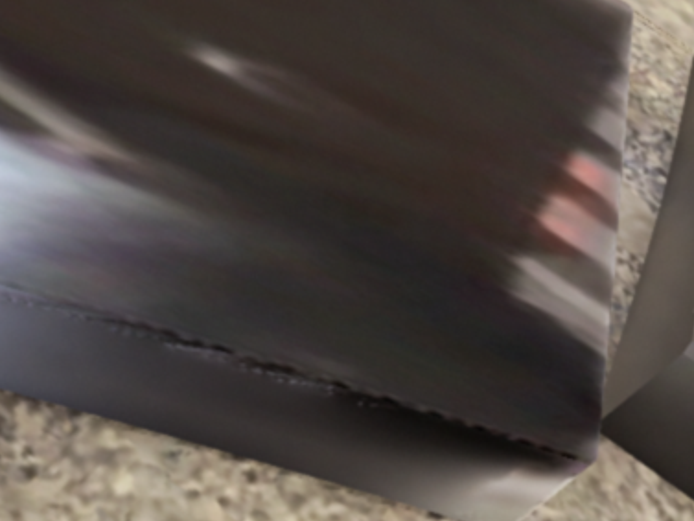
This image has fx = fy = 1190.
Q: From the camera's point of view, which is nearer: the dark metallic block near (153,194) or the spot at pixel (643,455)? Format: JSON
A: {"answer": "dark metallic block near (153,194)"}
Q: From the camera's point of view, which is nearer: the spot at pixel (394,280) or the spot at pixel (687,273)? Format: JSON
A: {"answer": "spot at pixel (394,280)"}
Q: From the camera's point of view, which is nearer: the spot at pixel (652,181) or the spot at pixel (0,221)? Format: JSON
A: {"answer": "spot at pixel (0,221)"}
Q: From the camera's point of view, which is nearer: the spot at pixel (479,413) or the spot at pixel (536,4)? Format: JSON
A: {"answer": "spot at pixel (479,413)"}
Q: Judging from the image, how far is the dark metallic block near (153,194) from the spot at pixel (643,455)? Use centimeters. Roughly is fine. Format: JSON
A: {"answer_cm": 20}
